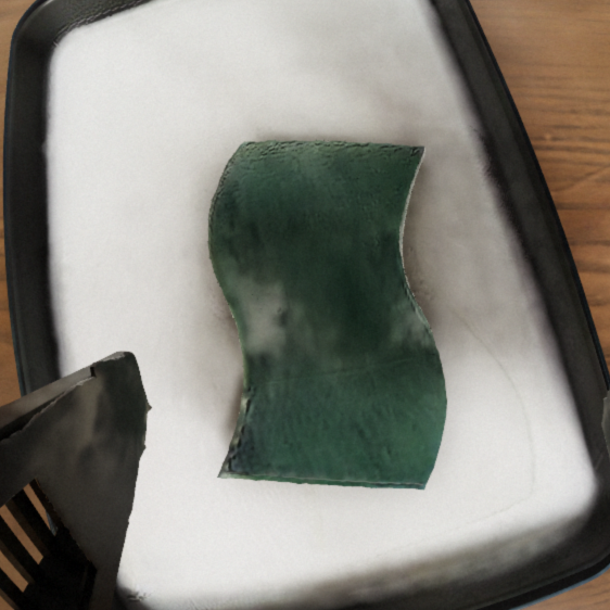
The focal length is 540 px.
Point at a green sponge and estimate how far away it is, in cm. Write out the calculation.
Location: (287, 289)
Edges: (319, 140), (334, 485)
Apparent size = √((334 - 319)² + (485 - 140)²) = 345 px
Physical size ≈ 11.1 cm
Depth = focal length · physical size / apparent size = 540 · 11.1 / 345 = 17.4 cm
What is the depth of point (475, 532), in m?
0.163
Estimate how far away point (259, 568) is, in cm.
15.7
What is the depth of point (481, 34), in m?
0.186
